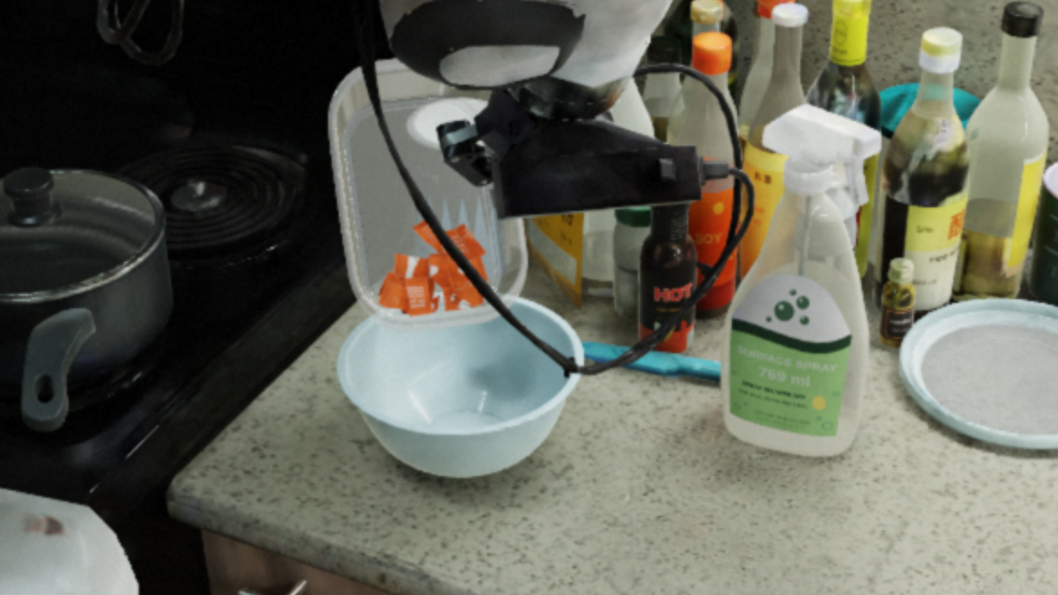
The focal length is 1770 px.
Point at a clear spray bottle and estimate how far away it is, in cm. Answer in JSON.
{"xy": [802, 339], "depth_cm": 128.3}
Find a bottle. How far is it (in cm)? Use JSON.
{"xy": [925, 179], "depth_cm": 139.9}
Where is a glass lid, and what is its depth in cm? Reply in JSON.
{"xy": [119, 219], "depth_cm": 136.2}
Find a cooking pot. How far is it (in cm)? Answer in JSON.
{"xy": [141, 300], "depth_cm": 135.2}
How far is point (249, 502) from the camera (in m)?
1.323
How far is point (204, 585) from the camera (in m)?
1.431
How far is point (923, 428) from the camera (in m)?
1.369
